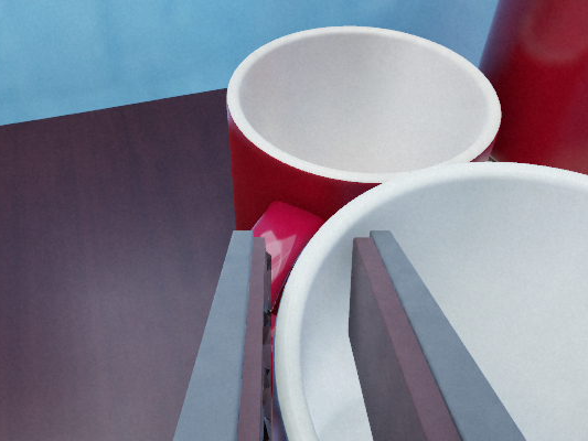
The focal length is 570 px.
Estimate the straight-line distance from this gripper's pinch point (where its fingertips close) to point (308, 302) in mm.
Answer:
13

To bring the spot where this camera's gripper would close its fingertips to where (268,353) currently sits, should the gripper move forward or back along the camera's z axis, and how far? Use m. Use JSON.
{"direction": "back", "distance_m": 0.032}

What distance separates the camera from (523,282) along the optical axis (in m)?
0.124

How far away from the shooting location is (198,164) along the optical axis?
366 mm

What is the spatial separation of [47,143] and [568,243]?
34.8 cm

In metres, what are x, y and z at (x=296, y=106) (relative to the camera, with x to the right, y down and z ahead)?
(0.001, -0.042, 0.210)

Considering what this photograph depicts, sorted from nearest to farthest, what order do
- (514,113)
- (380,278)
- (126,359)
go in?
(380,278), (514,113), (126,359)

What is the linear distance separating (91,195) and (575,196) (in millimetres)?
296

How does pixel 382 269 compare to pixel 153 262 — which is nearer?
pixel 382 269

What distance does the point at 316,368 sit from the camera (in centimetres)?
11.8

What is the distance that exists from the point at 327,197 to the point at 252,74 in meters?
0.057

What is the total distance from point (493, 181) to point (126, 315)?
0.223 m

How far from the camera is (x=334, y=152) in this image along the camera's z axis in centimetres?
23.2

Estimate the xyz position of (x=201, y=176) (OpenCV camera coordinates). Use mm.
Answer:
(-59, -28, 358)

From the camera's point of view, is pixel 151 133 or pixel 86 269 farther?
pixel 151 133

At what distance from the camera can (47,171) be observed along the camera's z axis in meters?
0.357

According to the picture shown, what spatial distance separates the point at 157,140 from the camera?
1.253ft

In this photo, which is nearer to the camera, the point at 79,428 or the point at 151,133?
the point at 79,428

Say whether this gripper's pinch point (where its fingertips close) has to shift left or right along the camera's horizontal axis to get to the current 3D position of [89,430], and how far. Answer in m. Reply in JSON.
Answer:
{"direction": "left", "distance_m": 0.092}

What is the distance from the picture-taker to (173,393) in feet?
0.840

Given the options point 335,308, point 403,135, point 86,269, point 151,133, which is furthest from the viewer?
point 151,133

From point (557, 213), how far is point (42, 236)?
0.286 metres

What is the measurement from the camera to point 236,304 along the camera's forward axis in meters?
0.072

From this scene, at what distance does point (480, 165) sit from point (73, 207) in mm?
284

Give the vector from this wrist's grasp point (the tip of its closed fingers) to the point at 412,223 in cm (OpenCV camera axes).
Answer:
(2.0, -1.1, 1.0)

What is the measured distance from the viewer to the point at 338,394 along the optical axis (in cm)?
14.7

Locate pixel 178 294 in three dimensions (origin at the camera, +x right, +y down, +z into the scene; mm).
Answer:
(-61, 39, 294)
